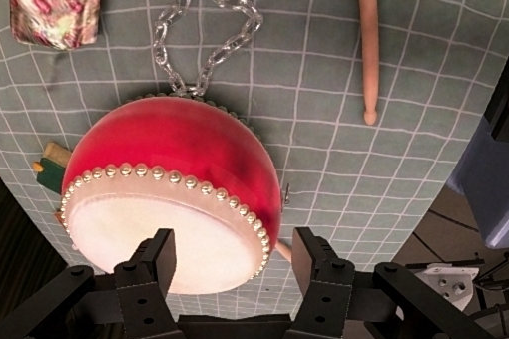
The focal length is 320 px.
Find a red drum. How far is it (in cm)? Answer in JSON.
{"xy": [230, 208], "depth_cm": 25.8}
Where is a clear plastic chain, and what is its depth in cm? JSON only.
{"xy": [227, 51], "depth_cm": 27.5}
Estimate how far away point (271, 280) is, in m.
0.630
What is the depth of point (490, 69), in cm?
25.1
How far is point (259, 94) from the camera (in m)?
0.316
